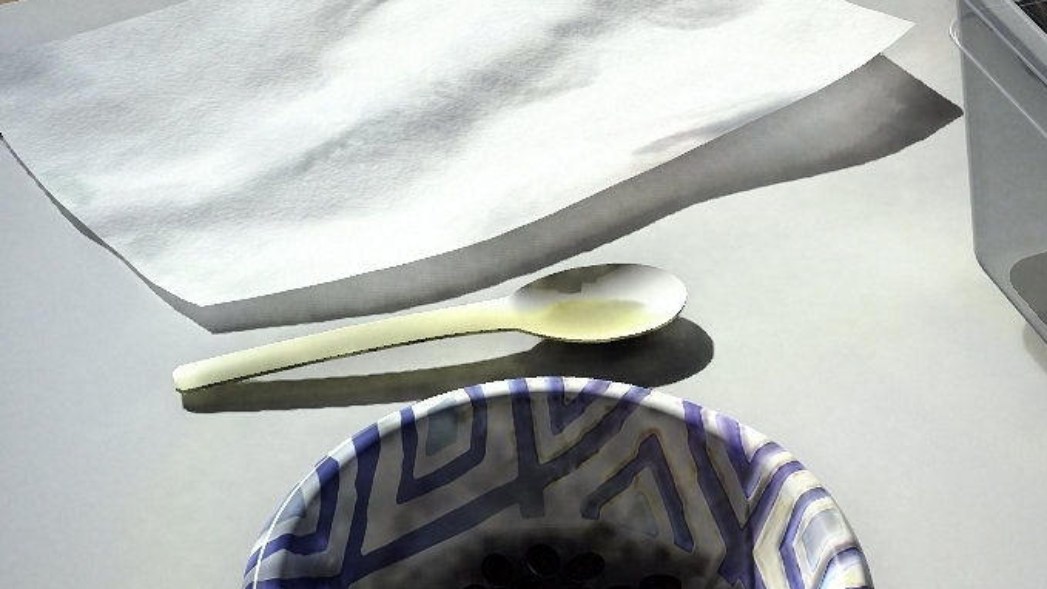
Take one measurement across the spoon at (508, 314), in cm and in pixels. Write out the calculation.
Actual size ≈ 12.3 cm
Edges: (270, 344), (685, 292)
Size in the image = sqrt((685 - 270)^2 + (344 - 292)^2) = 418 px
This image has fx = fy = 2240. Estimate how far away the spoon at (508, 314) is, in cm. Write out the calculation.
Depth = focal length * actual size / size in the image = 2240 * 12.3 / 418 = 65.9 cm
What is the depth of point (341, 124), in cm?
73.1
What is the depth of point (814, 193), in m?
0.716
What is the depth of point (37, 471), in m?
0.612
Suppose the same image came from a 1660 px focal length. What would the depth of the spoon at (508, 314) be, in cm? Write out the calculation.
Depth = focal length * actual size / size in the image = 1660 * 12.3 / 418 = 48.8 cm
